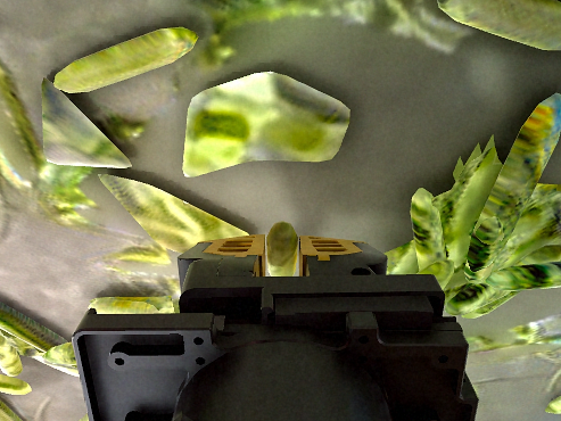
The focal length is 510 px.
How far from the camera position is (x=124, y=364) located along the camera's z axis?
0.412 ft

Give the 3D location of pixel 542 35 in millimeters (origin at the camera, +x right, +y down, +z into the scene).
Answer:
(83, -56, 160)

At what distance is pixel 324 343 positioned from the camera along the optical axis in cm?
12.4

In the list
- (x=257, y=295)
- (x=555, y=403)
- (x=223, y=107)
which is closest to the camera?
(x=257, y=295)

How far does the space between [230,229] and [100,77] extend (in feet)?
0.298

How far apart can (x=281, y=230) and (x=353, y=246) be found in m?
0.030

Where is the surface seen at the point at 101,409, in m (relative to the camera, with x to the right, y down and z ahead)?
(-0.048, 0.054, 0.137)

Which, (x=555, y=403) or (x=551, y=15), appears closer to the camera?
(x=551, y=15)

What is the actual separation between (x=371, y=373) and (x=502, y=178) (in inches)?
4.18

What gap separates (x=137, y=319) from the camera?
12.5 cm

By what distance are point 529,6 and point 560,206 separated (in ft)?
0.337

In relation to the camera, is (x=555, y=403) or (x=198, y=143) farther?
(x=555, y=403)

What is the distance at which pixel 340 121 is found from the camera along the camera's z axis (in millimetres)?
194

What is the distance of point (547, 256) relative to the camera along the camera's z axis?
8.93 inches

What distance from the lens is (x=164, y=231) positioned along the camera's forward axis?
0.242m

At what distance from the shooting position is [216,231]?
241 millimetres

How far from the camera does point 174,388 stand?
0.439 ft
